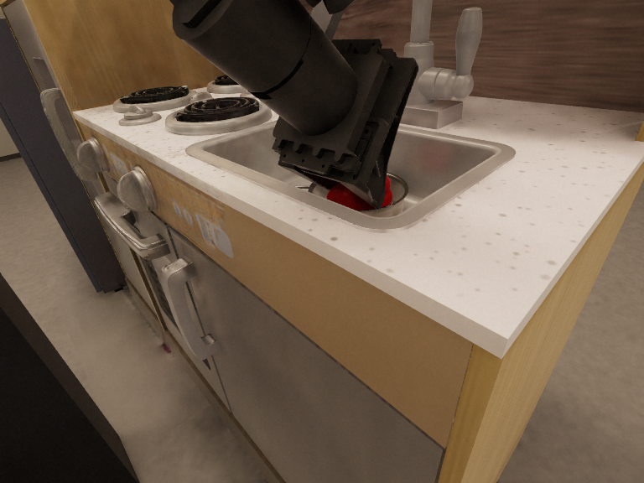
Q1. Find the distance between the stove knob located at <135, 111> and the camera. Answer in inches. Tell me briefly.
A1. About 18 in.

Q2. Find the distance between the tap spout located at <418, 19> and the camera. Answer in inches. Tell me briefly.
A2. About 13 in.

Q3. Find the distance between the tap lever located at <465, 61> and the camera. Answer in inches. Tell me briefly.
A3. About 13 in.

Q4. Find the distance between the panel knob located at <135, 184> and the camera. Answer in inches. Tell me briefly.
A4. About 16 in.

